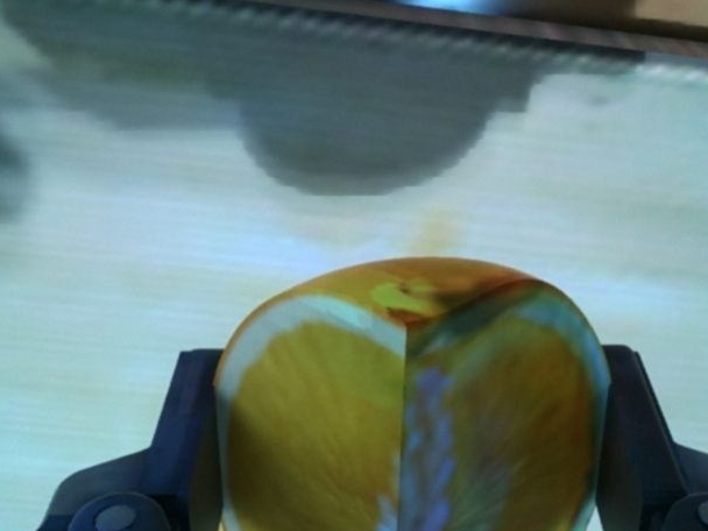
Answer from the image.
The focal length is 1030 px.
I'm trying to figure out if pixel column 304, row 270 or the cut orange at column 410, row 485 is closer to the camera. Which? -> The cut orange at column 410, row 485 sits closer.
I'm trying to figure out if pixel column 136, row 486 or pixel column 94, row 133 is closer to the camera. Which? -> Pixel column 136, row 486 sits closer.
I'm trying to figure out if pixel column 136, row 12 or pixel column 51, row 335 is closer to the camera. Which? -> Pixel column 136, row 12 sits closer.
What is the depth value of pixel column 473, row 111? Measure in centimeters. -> Approximately 24.9 centimetres.
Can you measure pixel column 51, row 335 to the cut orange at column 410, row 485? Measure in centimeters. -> That's roughly 17.2 centimetres.
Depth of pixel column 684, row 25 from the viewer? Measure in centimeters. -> About 25.4 centimetres.
